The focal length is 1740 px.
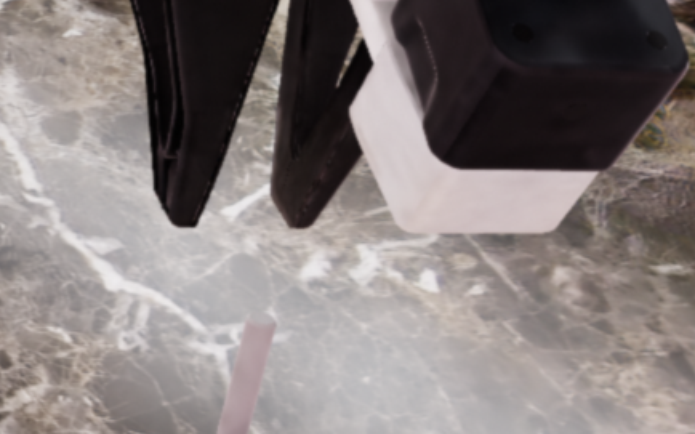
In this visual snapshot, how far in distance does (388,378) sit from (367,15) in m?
0.314

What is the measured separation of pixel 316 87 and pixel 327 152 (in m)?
0.023

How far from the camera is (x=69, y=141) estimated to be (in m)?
0.639

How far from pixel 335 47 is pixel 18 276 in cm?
25.2

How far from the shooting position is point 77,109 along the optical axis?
25.59 inches

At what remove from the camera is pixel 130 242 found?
60.8 centimetres

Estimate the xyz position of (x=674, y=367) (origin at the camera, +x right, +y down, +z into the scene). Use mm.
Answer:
(110, 50, 582)

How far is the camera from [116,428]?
0.556m

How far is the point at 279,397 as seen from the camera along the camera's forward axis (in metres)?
0.566

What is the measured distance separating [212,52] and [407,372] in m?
0.269

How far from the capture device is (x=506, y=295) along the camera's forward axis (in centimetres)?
59.9

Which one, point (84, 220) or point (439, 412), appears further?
point (84, 220)

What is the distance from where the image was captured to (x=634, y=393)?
0.574m

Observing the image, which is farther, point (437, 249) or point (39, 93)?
point (39, 93)

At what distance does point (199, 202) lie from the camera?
14.12 inches

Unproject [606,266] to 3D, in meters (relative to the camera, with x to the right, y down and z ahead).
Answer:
(0.091, 0.017, 0.610)

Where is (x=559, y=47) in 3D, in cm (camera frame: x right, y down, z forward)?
(3.0, -2.4, 24.2)

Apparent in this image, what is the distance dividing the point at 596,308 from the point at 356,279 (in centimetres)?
8.3

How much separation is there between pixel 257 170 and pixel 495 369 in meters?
0.120

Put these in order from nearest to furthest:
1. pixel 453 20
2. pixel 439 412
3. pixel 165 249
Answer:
pixel 453 20, pixel 439 412, pixel 165 249

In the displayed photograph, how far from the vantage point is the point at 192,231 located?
612 mm

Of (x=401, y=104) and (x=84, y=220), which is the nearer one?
(x=401, y=104)

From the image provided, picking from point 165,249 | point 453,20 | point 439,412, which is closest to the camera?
point 453,20
